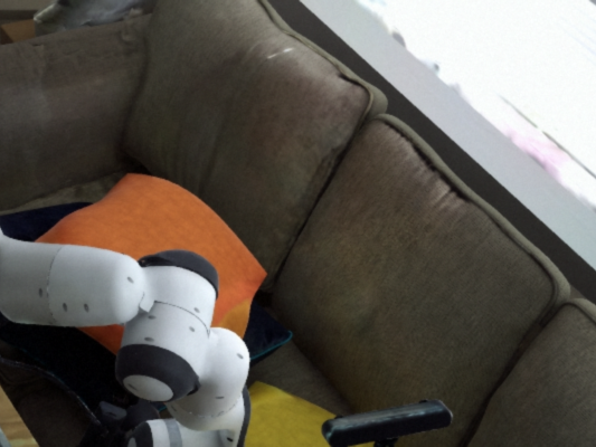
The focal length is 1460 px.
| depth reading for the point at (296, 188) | 10 feet |
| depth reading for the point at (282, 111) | 10 feet |
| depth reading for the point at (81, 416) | 9 feet |
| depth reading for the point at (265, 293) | 10 feet |
